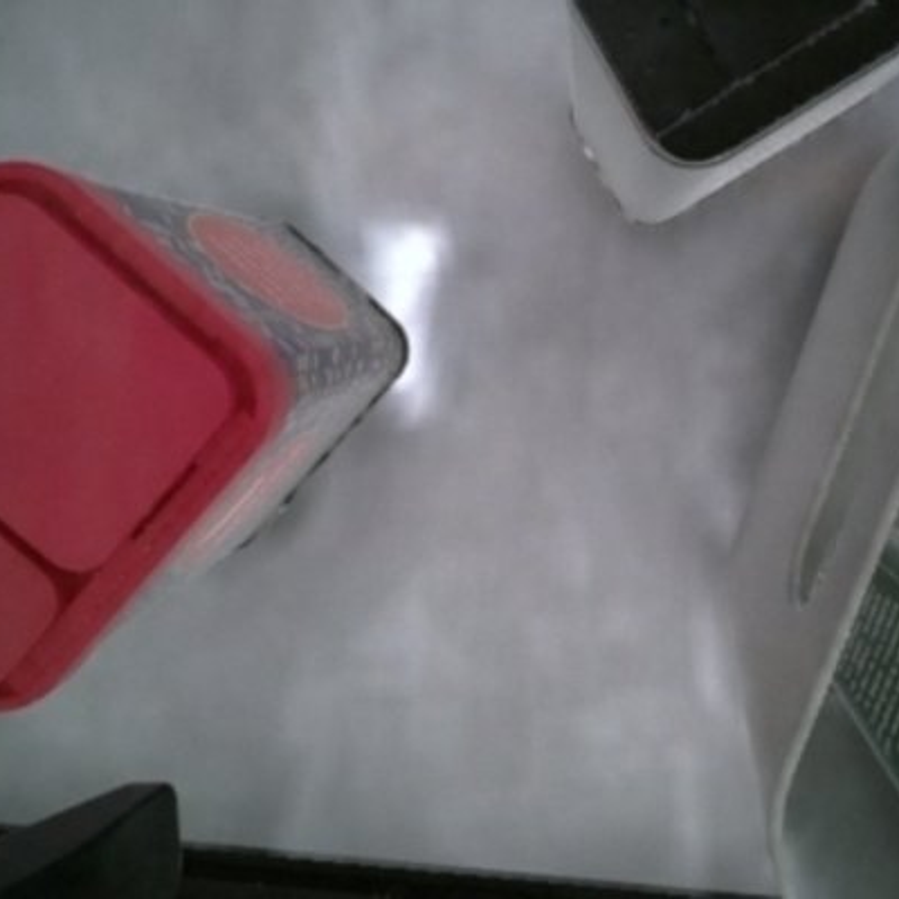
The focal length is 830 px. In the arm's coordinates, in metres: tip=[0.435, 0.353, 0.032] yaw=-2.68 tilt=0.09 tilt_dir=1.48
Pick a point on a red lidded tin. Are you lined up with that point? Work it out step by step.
Red lidded tin: at (95, 396)
Going straight down, the gripper lands at: (596, 534)
Gap right in the image ≈ -0.063 m
Gap up in the image ≈ 0.040 m
Image right, in the arm's axes = (cos(yaw), sin(yaw)) = (cos(-2.68), sin(-2.68)) = (-0.895, -0.445)
Image up, in the arm's axes = (-sin(yaw), cos(yaw)) = (0.445, -0.895)
Move = gap right · image right + gap up · image up = -0.063 · (-0.895, -0.445) + 0.040 · (0.445, -0.895) = (0.074, -0.008) m
Goal = tip + move = (0.435, 0.353) + (0.074, -0.008) = (0.509, 0.345) m
Distance to move = √(0.074² + (-0.008)²) = 0.074 m
Lined up (within 0.02 m)? 0.074 ≥ 0.02, so no
